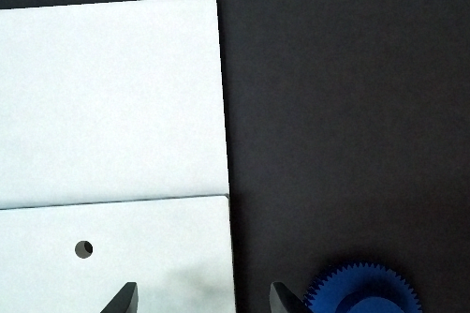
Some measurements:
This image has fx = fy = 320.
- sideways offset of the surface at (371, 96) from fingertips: Right: 98 millimetres.
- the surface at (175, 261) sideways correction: Left: 13 millimetres.
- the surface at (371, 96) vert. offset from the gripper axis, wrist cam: Up: 66 millimetres.
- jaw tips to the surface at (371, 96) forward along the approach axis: 86 millimetres.
